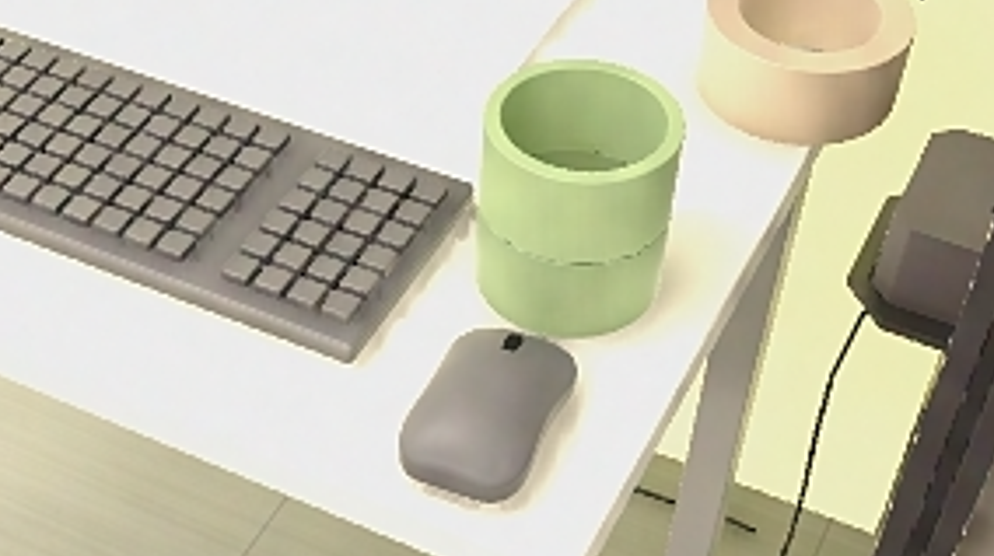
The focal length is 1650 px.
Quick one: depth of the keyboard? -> 850 mm
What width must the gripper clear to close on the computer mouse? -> 58 mm
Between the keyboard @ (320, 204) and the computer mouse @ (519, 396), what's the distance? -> 174 mm
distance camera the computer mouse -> 741 mm
